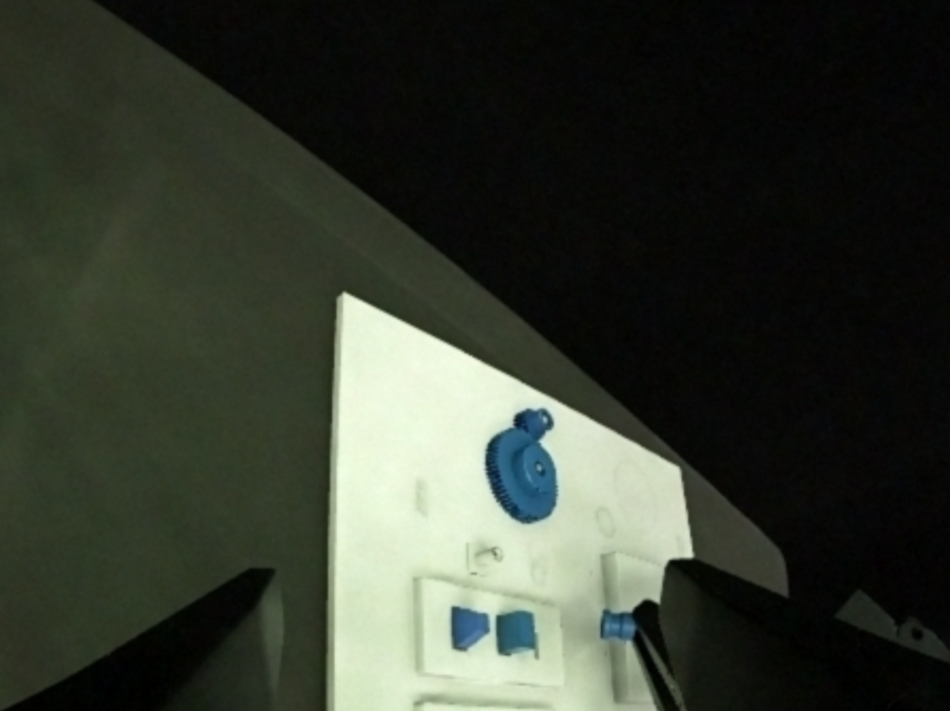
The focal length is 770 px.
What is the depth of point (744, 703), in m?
0.083
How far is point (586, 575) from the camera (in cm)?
51.5
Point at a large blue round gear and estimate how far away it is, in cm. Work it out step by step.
Position in the image: (508, 458)
Edge pixels: (500, 432), (544, 519)
Size in pixels = sqrt((544 - 500)**2 + (519 - 432)**2) = 97 px
Physical size ~ 6.2 cm
Distance = focal length * physical size / size in pixels = 770 * 6.2 / 97 = 49.2 cm
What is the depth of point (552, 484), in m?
0.483
